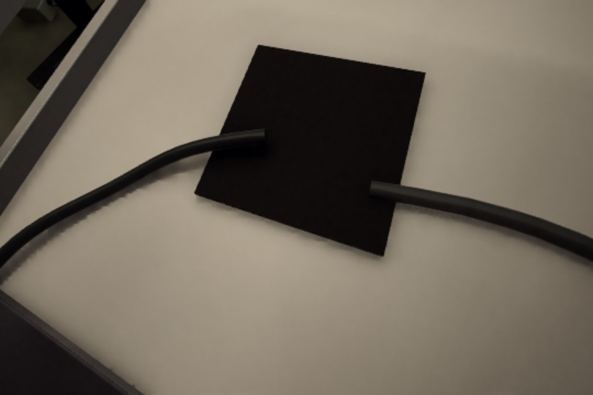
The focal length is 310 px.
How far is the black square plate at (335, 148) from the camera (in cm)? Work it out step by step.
Real size ≈ 7.3 cm
Opposite edges: (224, 123), (403, 164)
Size in the image = √((403 − 224)² + (164 − 123)²) = 184 px
Distance = focal length × real size ÷ size in the image = 310 × 7.3 ÷ 184 = 12.3 cm
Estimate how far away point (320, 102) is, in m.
0.125
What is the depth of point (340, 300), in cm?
10.4
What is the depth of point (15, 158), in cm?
14.1
